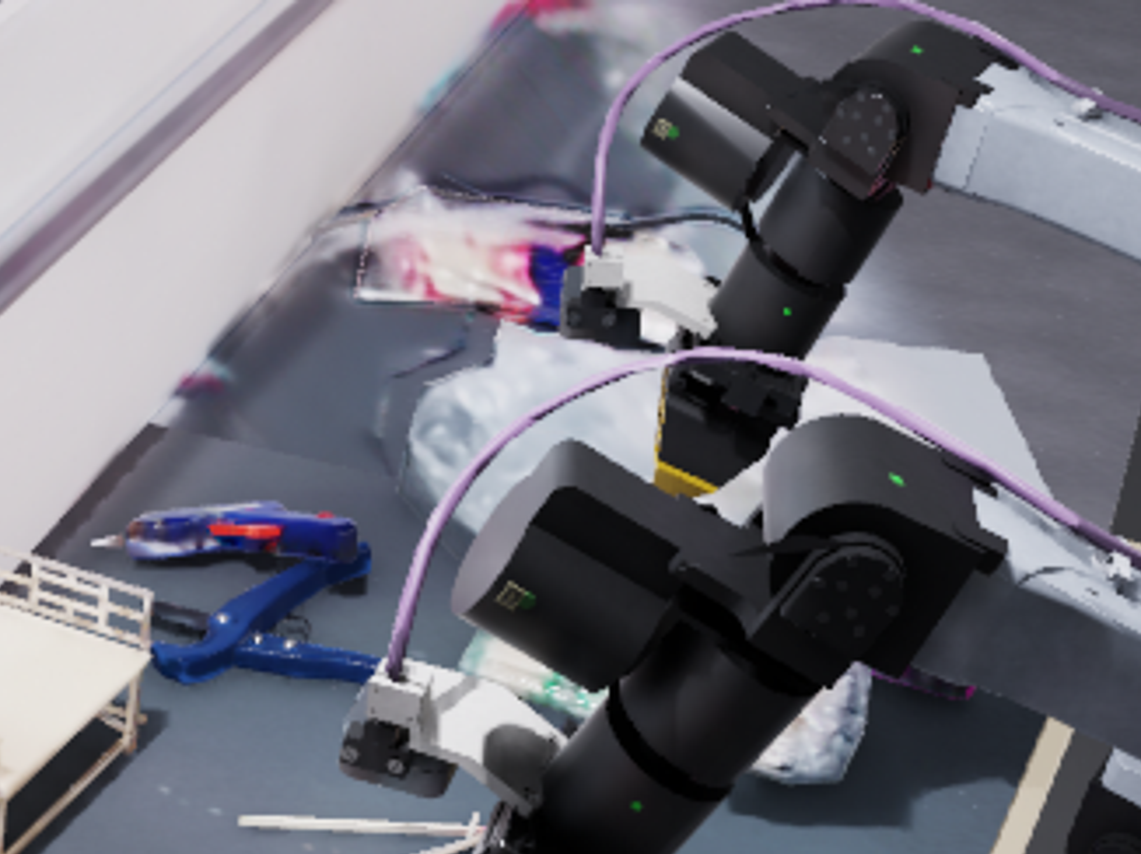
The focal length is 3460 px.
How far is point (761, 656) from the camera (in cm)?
120.6
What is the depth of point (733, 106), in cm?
171.8
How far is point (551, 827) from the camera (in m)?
1.256
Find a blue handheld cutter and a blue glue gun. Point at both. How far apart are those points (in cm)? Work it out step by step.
Blue handheld cutter: pixel (278, 656), depth ≈ 208.1 cm
Blue glue gun: pixel (169, 530), depth ≈ 217.2 cm
Difference across the image ≈ 10.6 cm
Depth difference = 217.2 − 208.1 = 9.1 cm
Distance = √(difference across the image² + depth difference²) = √(10.6² + 9.1²) = 14.0 cm
